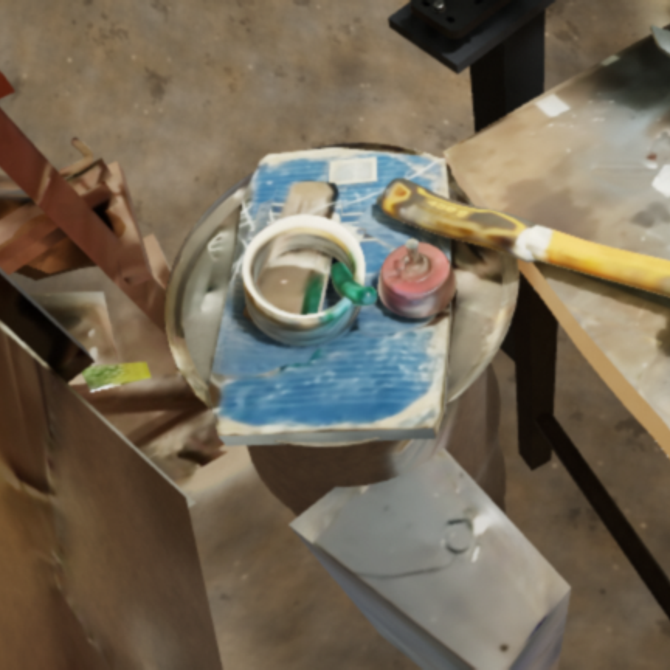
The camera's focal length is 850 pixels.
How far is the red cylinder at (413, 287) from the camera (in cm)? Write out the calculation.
True span ≈ 6.3 cm
Edge pixels: (400, 316), (434, 246)
Span in the image = √((434 − 400)² + (316 − 246)²) = 78 px
Depth = focal length × true span ÷ span in the image = 850 × 6.3 ÷ 78 = 68.7 cm
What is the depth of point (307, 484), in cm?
82.7
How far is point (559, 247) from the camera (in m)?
0.647
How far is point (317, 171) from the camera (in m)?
0.795
